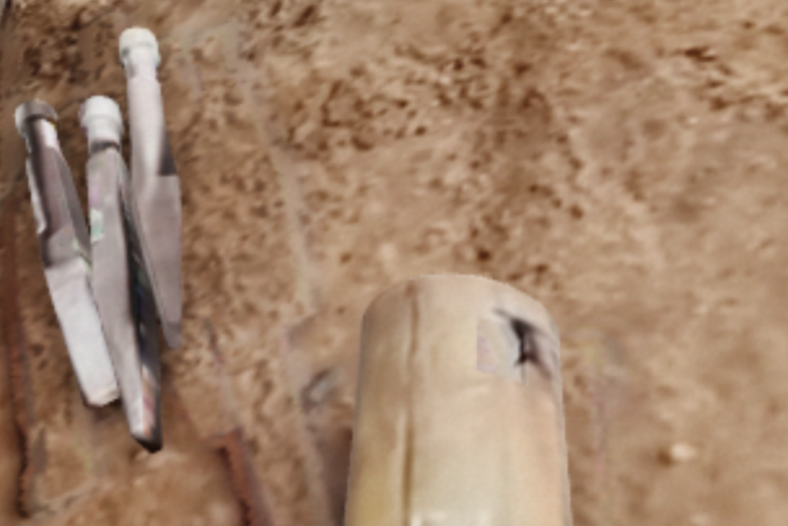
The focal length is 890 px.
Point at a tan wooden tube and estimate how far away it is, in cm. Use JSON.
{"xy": [465, 421], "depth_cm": 22.9}
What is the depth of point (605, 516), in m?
0.274
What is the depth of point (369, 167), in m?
0.389
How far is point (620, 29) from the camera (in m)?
0.396
